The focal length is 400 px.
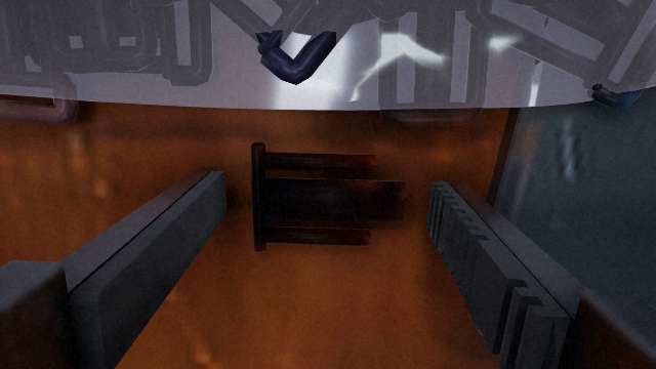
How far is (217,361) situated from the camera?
0.12 meters

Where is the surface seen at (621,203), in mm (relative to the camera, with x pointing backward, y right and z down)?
(-96, 71, 5)

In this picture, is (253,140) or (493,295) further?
(253,140)

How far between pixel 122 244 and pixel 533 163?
0.09 m

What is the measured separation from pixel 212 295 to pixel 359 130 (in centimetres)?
6.1

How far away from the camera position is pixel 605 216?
97mm

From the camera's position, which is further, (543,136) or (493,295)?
(543,136)

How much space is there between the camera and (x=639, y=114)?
91 millimetres

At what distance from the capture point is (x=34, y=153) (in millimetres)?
103

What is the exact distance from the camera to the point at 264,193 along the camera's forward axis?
0.325 ft

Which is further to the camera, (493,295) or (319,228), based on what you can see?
(319,228)

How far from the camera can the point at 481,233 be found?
6.6 centimetres

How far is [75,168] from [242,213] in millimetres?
45

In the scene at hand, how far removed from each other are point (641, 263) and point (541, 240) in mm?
26

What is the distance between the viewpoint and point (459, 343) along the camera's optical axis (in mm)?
113

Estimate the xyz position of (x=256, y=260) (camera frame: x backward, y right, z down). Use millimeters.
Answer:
(-109, -19, 21)

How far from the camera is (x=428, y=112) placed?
0.09 meters

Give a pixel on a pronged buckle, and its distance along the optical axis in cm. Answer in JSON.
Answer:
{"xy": [284, 193], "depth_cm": 9.9}
